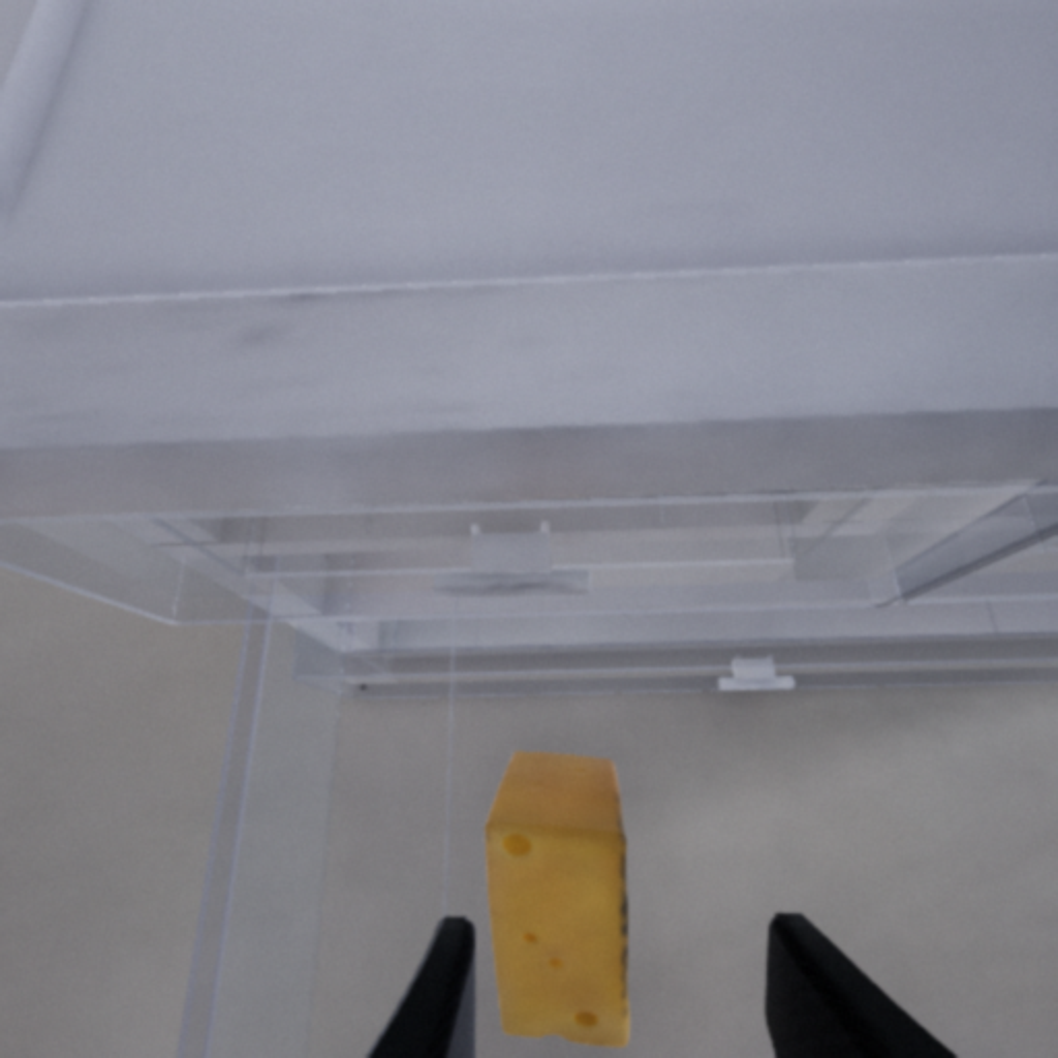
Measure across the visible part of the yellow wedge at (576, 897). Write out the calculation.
Physical size ≈ 3.3 cm
Endpoints: (488, 901), (627, 896)
Apparent size = √((627 - 488)² + (901 - 896)²) = 139 px
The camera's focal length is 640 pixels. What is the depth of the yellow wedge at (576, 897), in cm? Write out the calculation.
Depth = focal length · physical size / apparent size = 640 · 3.3 / 139 = 15.2 cm
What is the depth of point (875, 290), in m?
0.072
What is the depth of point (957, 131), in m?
0.085
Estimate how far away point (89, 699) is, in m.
0.293
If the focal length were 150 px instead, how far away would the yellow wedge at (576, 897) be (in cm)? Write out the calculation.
Depth = focal length · physical size / apparent size = 150 · 3.3 / 139 = 3.6 cm
